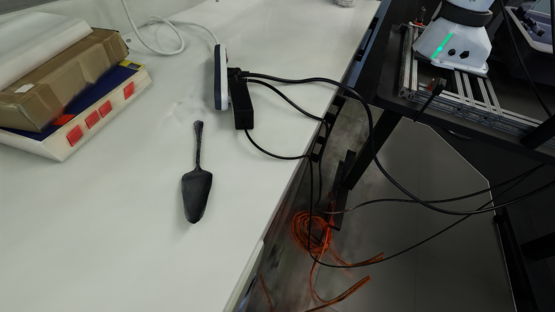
Of the power strip located at (220, 69) and the white rectangular slab located at (16, 46), the one farther from the camera is the power strip.
Between the flat cardboard carton located at (31, 92) and the spot at pixel (485, 66), the more distant from the lens is the spot at pixel (485, 66).
The spot at pixel (319, 148) sits 166.2 cm from the camera.
Between the spot at pixel (485, 66) and the flat cardboard carton located at (31, 92), the distance is 106.6 cm.
In camera coordinates, the flat rectangular box located at (57, 134) has a depth of 35.5 cm.
The difference in camera distance, the spot at pixel (390, 271) minus the spot at pixel (294, 169), is 75.2 cm.
Measured point to point, the power strip located at (220, 69) and the flat rectangular box located at (57, 134) are 30.7 cm apart.
The 3D distance between the spot at pixel (294, 169) and the white rectangular slab located at (16, 46) comes to 47.4 cm.
